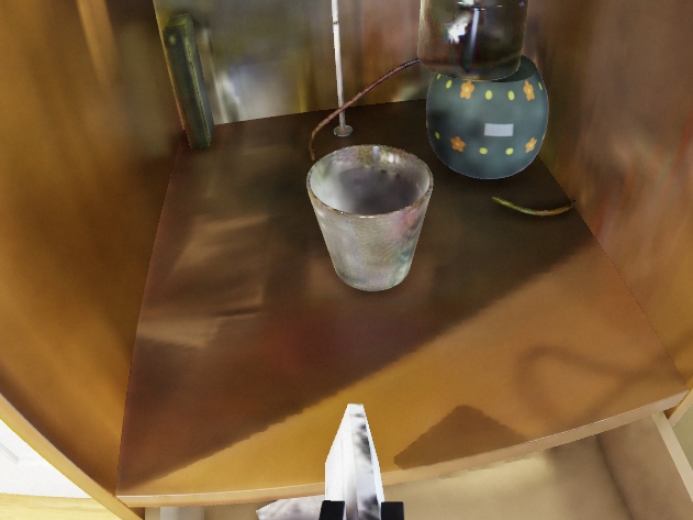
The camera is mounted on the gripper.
Given the long thin box at pixel <194, 85> and the jar at pixel <464, 43>, the farther one from the lens is the long thin box.
The breadth of the cup is about 6.7 centimetres.
The cup appears at a camera distance of 34.7 centimetres.
The distance from the camera to the rounded floral container comes out to 38.5 centimetres.
